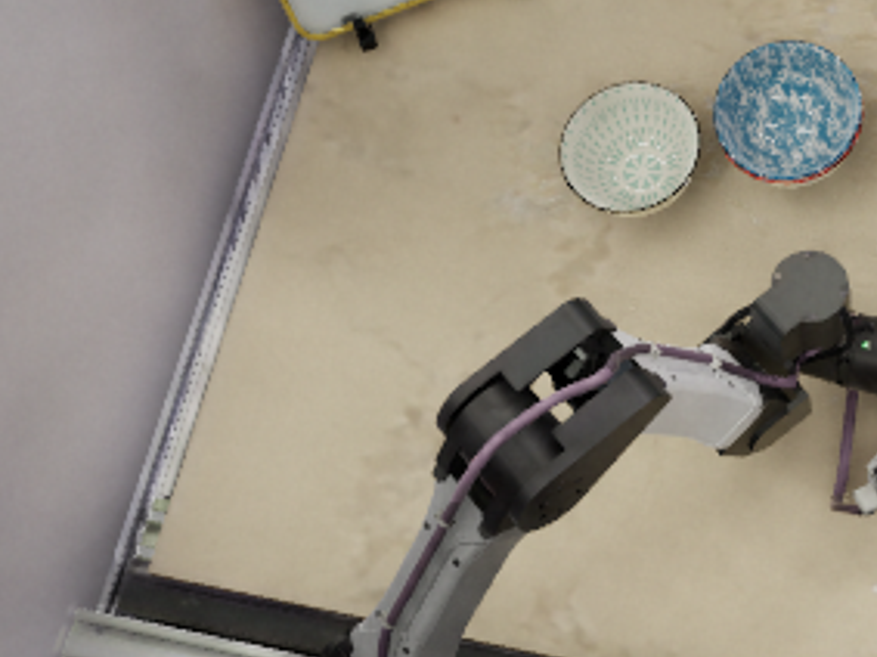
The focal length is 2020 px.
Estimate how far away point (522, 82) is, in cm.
174.6
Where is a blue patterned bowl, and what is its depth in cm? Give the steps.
Position in the image: (810, 119)
Edge pixels: (712, 110), (860, 110)
Size in the image = 860 - 712 = 148 px
True size ~ 11.9 cm
Distance = focal length * true size / size in the image = 2020 * 11.9 / 148 = 162.4 cm
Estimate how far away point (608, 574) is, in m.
1.565
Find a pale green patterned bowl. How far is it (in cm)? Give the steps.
Position in the image: (612, 165)
Edge pixels: (598, 210), (660, 86)
Size in the image = sqrt((660 - 598)**2 + (210 - 86)**2) = 139 px
True size ~ 11.8 cm
Distance = focal length * true size / size in the image = 2020 * 11.8 / 139 = 171.5 cm
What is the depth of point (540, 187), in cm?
170.4
